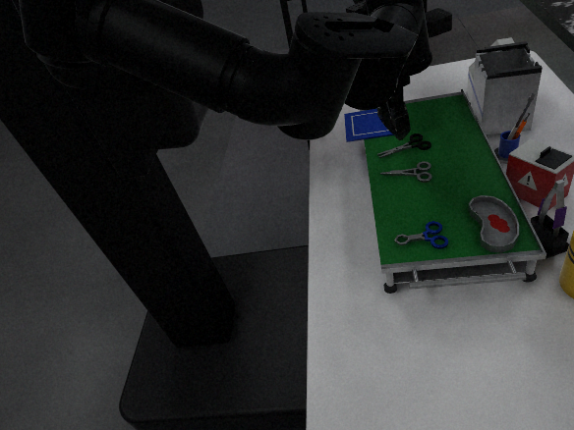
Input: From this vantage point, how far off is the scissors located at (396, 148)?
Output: 36.3 inches.
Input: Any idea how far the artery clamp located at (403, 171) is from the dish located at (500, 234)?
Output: 9.0 inches.
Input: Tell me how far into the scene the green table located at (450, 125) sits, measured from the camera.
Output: 37.6 inches.
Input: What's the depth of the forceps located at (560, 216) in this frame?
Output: 27.7 inches.
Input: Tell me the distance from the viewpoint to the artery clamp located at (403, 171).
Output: 34.1 inches.
